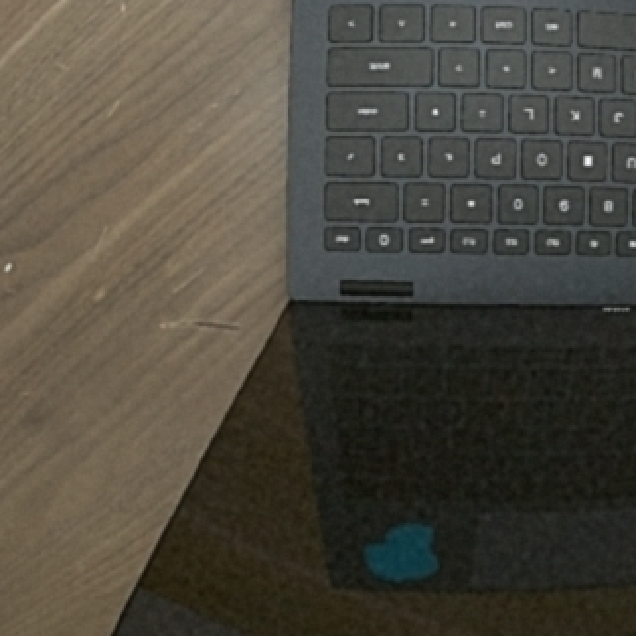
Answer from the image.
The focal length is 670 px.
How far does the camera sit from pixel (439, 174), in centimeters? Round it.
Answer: Approximately 26 centimeters.
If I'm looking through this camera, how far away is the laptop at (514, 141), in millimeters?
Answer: Approximately 251 millimeters.
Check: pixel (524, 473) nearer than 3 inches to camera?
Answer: No.
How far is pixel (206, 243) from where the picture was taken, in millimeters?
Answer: Approximately 292 millimeters.
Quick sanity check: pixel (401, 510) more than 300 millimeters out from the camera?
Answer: No.
